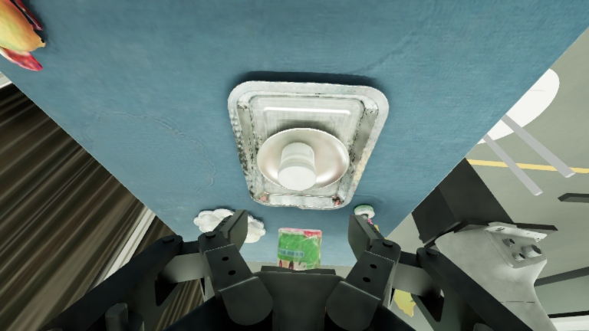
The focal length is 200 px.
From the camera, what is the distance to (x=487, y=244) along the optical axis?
423 millimetres

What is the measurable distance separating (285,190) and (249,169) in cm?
9.5

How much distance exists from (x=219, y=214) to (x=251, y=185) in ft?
0.537

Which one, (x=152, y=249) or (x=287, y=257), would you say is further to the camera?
(x=287, y=257)

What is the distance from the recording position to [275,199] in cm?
38.7

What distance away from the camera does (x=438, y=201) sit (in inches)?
20.09

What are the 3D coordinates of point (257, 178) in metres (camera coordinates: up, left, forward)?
(-0.023, 0.065, 0.342)

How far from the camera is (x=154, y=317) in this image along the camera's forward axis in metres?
0.079

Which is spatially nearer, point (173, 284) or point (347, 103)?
point (173, 284)

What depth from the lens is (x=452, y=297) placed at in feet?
0.237

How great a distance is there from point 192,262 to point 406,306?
30.7 centimetres

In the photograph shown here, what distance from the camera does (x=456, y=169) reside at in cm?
56.1

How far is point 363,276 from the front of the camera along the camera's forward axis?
70 millimetres

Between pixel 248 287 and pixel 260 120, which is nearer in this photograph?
pixel 248 287

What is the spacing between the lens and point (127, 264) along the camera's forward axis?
0.078 meters

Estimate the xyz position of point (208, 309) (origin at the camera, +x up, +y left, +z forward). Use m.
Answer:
(-0.045, 0.027, 0.061)

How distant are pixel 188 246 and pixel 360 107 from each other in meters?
0.223
